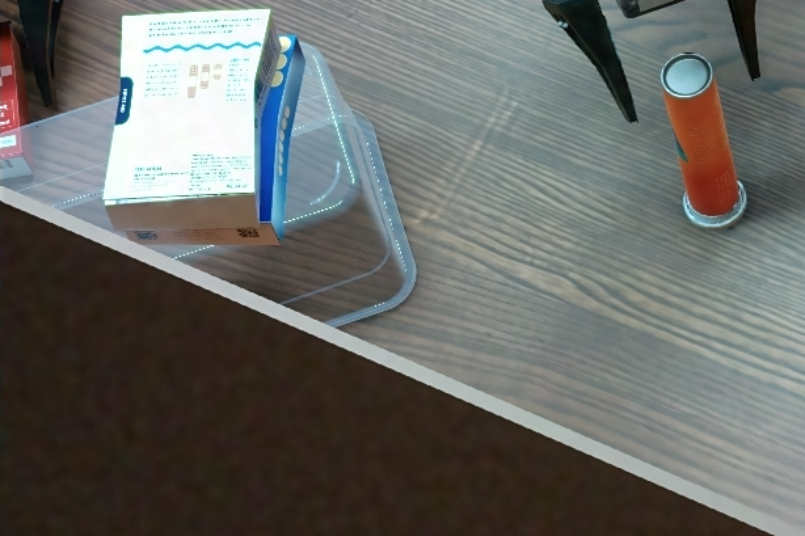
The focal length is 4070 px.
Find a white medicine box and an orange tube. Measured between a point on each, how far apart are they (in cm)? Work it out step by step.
White medicine box: at (230, 62), depth ≈ 210.4 cm
Orange tube: at (694, 72), depth ≈ 211.3 cm
Gap in the image plane ≈ 24.0 cm
Depth gap = 211.3 - 210.4 = 0.9 cm
Distance = sqrt(gap in the image plane^2 + depth gap^2) = sqrt(24.0^2 + 0.9^2) = 24.0 cm
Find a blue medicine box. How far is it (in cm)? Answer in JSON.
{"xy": [274, 106], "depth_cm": 213.5}
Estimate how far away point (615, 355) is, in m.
2.185
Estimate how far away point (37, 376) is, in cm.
147.2
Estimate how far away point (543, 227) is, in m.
2.231
